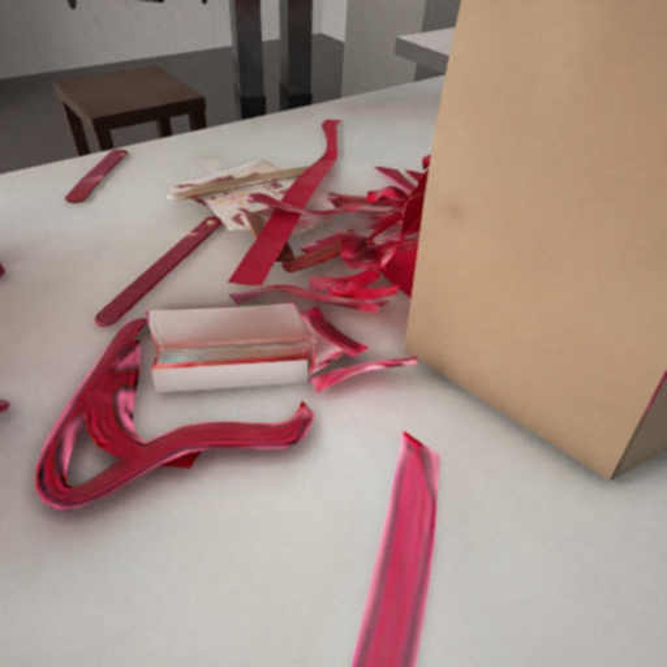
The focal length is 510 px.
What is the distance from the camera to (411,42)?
793 millimetres

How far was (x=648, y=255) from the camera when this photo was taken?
0.188m

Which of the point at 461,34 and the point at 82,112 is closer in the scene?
the point at 461,34

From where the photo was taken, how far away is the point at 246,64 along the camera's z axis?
953 millimetres

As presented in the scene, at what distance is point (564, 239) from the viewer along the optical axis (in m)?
0.207

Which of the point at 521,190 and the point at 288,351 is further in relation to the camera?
the point at 288,351

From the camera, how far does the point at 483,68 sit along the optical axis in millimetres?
201

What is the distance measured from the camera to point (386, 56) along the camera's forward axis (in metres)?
2.104

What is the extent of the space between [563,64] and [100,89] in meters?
1.487

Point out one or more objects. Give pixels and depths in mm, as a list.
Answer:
- dark red strap [176, 253]: 356 mm
- loose red ribbon [405, 568]: 210 mm
- red strip [252, 262]: 313 mm
- white folded card [218, 332]: 283 mm

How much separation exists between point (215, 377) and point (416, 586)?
138 mm

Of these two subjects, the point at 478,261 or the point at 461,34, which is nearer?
the point at 461,34

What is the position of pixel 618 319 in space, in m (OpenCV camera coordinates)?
(0.114, -0.005, 0.206)

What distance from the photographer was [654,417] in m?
0.222

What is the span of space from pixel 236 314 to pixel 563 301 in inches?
7.01

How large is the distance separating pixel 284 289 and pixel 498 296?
0.455ft

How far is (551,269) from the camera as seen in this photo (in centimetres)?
21.6

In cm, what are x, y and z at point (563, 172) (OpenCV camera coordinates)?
(8.8, -6.2, 19.6)
